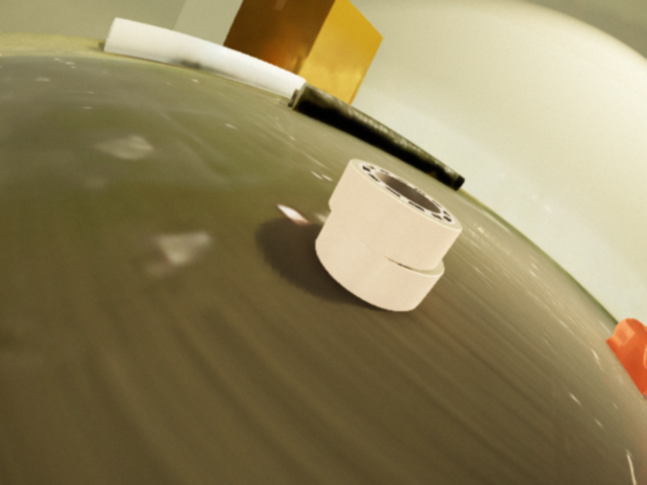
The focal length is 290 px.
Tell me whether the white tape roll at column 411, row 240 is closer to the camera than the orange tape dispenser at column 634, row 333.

yes

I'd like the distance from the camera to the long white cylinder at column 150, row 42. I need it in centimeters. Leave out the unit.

37.2

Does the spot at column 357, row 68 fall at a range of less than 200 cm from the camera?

yes

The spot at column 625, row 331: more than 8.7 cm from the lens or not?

yes

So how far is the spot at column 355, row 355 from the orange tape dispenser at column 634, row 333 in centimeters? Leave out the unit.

36.7

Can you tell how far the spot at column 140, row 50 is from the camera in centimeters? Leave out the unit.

37.1

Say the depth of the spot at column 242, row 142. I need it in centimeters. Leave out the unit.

16.7

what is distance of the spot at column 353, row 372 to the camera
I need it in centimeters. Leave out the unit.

6.0

